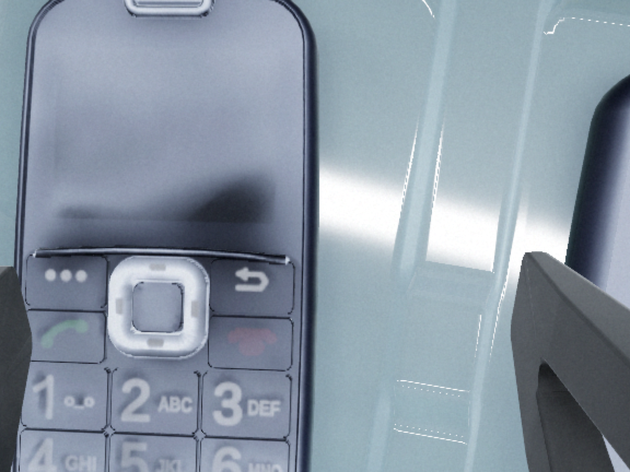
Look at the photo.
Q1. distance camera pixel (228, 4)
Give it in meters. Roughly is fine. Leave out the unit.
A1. 0.16

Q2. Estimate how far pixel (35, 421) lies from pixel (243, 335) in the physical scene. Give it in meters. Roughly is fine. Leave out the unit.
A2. 0.04

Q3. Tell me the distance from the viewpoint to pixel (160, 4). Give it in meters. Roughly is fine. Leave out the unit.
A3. 0.16

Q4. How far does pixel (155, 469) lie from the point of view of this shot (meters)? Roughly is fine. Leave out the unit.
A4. 0.16

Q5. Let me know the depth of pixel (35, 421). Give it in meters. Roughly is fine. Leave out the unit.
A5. 0.16

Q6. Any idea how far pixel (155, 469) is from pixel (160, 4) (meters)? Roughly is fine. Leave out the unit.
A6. 0.08

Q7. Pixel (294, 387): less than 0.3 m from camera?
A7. yes

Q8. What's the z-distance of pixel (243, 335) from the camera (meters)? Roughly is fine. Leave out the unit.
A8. 0.16

